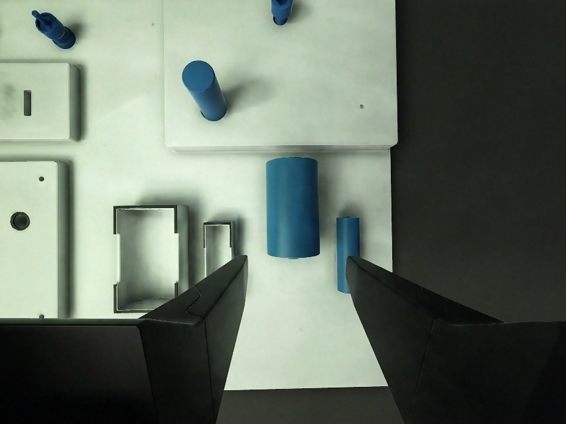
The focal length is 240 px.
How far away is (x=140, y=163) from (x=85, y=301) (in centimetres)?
10.2

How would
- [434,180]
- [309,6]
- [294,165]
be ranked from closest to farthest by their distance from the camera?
[294,165] → [309,6] → [434,180]

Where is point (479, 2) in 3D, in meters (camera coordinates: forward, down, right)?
(0.186, -0.156, 0.146)

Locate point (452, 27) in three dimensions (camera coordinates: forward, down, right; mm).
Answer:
(184, -137, 125)

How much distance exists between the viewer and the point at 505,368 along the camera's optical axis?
43 mm

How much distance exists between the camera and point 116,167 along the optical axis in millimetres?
162

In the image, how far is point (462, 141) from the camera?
7.24 inches

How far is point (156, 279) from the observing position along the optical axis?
0.162 metres

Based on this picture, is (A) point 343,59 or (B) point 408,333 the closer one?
(B) point 408,333

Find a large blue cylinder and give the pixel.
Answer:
(285, 224)

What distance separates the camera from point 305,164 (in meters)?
0.138

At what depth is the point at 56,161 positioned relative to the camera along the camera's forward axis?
5.99 inches

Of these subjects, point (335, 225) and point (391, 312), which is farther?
point (335, 225)

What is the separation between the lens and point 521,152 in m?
0.187

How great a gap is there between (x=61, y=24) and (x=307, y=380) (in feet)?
0.951

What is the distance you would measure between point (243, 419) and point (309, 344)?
7.3 centimetres

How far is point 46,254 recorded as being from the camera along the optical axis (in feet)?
0.493

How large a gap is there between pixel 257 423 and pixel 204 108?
0.708 feet
